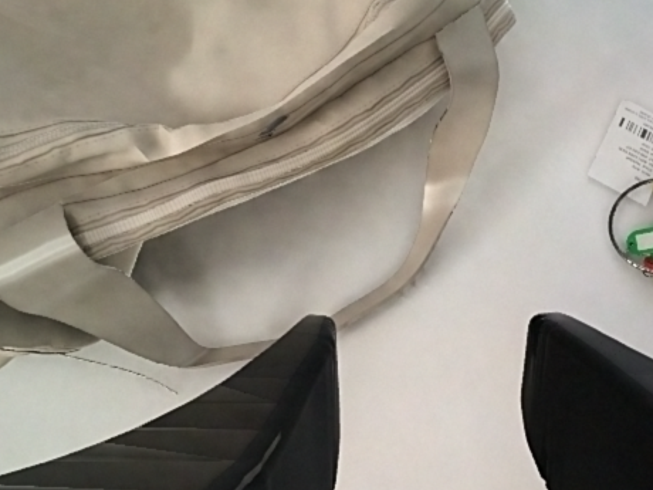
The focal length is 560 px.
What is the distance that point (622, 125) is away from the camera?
0.458m

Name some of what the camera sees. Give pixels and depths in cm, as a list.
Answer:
- white paper label [648, 137]: 45.4 cm
- beige duffel bag [107, 63]: 32.1 cm

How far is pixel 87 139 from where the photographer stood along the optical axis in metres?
0.253

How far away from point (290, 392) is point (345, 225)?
36.6 cm

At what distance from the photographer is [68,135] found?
0.255 meters

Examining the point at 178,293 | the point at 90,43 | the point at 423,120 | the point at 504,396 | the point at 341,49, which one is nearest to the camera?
the point at 341,49

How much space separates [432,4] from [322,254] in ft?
0.648

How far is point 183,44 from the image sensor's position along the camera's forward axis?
33.6cm

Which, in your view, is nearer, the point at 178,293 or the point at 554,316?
the point at 554,316

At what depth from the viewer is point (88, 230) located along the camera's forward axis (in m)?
0.263

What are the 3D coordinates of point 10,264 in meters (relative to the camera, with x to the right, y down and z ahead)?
(-0.130, 0.009, 0.252)

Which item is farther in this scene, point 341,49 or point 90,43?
point 90,43

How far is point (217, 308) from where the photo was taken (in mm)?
402

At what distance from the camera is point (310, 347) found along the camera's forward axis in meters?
0.076

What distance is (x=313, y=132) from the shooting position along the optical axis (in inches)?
11.28

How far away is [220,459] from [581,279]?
0.422m

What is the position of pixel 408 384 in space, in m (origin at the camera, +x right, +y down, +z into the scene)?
(0.059, 0.097, 0.384)

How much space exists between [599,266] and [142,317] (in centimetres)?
32.9
